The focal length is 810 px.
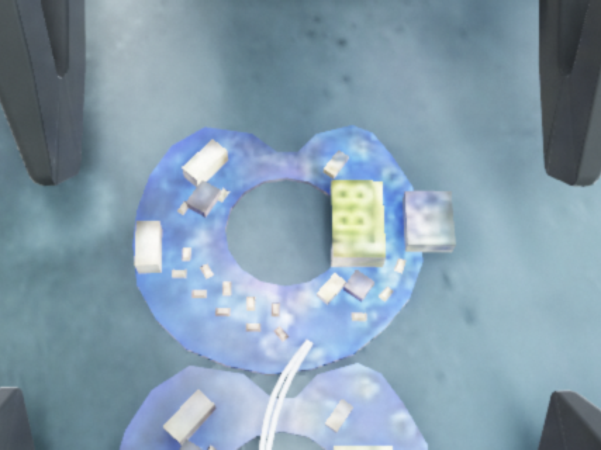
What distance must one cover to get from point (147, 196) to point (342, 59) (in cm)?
4.5

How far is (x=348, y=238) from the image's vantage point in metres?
0.13

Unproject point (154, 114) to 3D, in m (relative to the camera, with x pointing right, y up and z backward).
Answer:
(-0.027, 0.020, -0.147)

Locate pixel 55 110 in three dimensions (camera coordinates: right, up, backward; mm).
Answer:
(-34, 16, -111)

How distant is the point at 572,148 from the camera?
0.11 meters

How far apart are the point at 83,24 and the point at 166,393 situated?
0.06 m

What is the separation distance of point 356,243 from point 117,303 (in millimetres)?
40

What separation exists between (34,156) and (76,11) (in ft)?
0.09

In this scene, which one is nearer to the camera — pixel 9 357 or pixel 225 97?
pixel 9 357

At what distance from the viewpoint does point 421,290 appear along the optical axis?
134 millimetres

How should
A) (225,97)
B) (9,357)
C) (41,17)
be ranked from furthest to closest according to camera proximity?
1. (225,97)
2. (9,357)
3. (41,17)

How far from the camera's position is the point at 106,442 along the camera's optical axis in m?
0.12

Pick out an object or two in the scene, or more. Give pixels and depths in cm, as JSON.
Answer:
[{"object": "blue circuit board", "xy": [203, 308], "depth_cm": 13.1}]

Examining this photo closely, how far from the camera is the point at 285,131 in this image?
146 mm

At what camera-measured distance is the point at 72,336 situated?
13.0 centimetres

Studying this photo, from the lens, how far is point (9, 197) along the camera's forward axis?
0.14 m

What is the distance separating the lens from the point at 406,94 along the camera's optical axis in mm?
150

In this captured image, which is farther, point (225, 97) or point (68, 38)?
point (225, 97)
